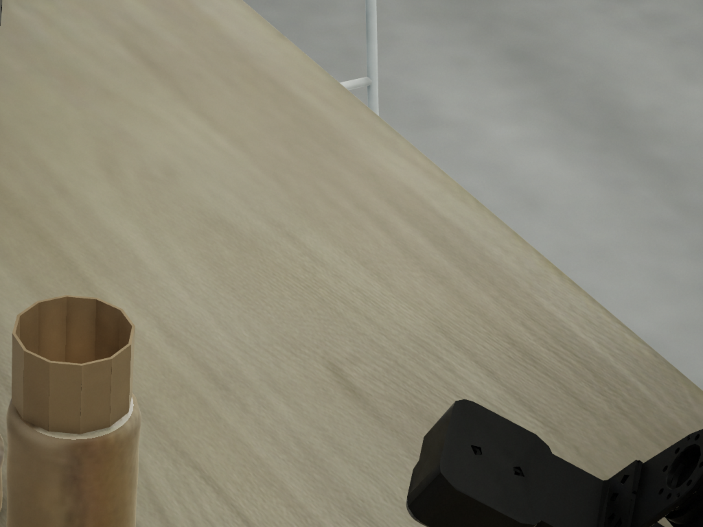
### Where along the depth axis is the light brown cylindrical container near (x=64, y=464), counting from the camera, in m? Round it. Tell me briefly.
About 1.3 meters.

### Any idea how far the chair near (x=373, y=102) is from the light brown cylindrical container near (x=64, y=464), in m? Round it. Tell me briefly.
It comes to 1.7 meters.

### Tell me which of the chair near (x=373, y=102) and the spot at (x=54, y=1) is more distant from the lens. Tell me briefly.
It's the chair near (x=373, y=102).

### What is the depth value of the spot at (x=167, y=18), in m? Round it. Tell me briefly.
Around 2.0 meters.

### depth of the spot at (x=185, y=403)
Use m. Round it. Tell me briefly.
1.6 meters from the camera.

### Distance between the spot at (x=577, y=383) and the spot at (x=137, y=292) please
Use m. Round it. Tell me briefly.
0.3 meters

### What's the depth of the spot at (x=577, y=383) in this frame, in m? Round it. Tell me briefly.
The camera is 1.6 meters from the spot at (x=577, y=383).

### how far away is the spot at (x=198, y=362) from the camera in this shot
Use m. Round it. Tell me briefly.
Around 1.6 meters.

